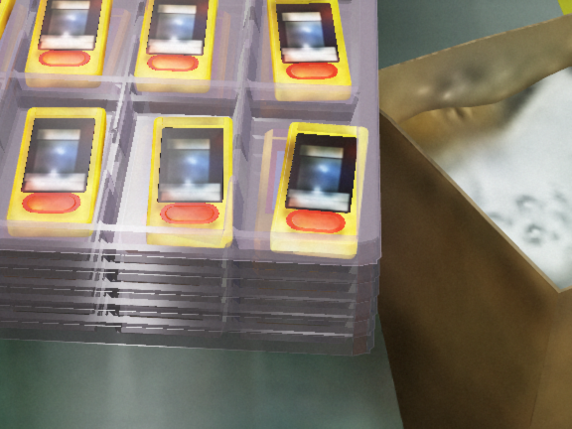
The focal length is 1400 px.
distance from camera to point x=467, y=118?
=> Approx. 1.68 metres.
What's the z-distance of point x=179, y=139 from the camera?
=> Approx. 1.01 metres.
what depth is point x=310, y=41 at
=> Approx. 1.10 metres.
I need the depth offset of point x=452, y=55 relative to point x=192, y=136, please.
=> Approx. 0.61 metres.
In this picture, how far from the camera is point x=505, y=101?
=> Approx. 1.71 metres.
